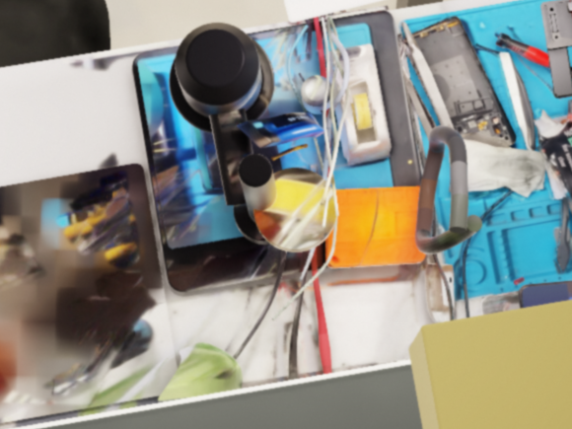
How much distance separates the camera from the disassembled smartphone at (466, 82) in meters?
about 2.53 m
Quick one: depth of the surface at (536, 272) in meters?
about 2.51 m
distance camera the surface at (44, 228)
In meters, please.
about 2.52 m
